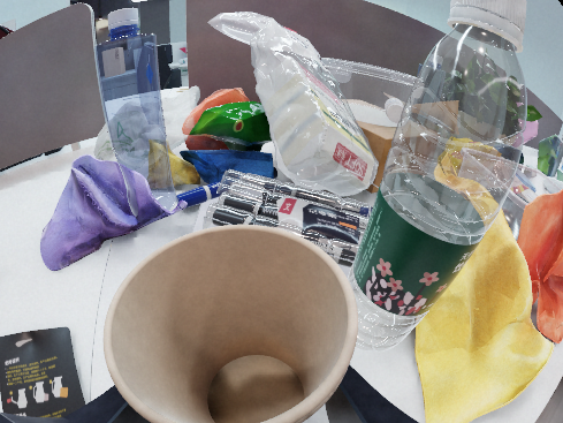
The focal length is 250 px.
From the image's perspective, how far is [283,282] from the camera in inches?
3.82

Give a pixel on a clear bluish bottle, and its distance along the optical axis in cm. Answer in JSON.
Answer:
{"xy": [132, 74], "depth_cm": 17.7}

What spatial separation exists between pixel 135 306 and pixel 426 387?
0.194m

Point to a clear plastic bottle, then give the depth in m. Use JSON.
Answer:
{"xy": [486, 121], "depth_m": 0.063}

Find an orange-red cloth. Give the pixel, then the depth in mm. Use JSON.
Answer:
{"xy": [545, 216], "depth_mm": 164}

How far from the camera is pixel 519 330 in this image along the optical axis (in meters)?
0.137

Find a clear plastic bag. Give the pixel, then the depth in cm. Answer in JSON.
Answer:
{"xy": [318, 156], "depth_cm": 22.1}

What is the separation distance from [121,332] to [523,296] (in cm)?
25.9

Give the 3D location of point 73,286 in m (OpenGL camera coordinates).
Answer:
(-0.203, -0.069, -0.181)

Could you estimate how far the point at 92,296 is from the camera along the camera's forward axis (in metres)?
0.177

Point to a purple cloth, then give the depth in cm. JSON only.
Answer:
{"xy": [69, 226], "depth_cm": 23.0}

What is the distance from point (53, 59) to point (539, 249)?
85.4 cm

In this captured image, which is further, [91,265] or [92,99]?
[92,99]

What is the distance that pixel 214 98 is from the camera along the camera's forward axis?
328 millimetres

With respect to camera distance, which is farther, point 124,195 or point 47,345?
point 124,195

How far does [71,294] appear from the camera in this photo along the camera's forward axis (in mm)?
174

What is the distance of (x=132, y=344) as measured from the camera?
0.202 ft

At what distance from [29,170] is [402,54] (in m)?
0.998

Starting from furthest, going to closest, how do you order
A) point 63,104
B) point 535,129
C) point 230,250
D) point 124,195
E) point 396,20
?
point 535,129, point 396,20, point 63,104, point 124,195, point 230,250

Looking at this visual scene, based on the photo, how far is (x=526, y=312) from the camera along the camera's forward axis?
0.426ft

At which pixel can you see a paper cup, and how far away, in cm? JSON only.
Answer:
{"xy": [205, 356], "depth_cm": 11.0}

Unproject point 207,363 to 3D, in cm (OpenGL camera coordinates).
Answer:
(-3.8, -7.9, -11.3)

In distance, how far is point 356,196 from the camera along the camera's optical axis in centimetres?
33.6
